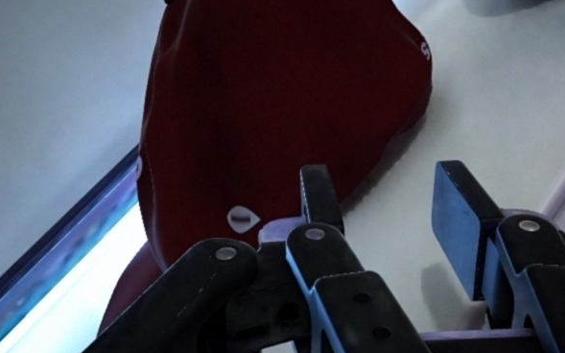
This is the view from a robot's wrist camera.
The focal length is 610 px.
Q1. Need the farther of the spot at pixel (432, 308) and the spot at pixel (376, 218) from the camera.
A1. spot at pixel (376, 218)

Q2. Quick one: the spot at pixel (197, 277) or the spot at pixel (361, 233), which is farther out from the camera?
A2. spot at pixel (361, 233)

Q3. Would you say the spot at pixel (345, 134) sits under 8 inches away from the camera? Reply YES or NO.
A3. NO.

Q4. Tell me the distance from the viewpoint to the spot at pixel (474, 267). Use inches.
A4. 5.5

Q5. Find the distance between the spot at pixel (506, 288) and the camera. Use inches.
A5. 5.1

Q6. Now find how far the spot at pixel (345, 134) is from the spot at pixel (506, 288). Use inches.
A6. 6.1

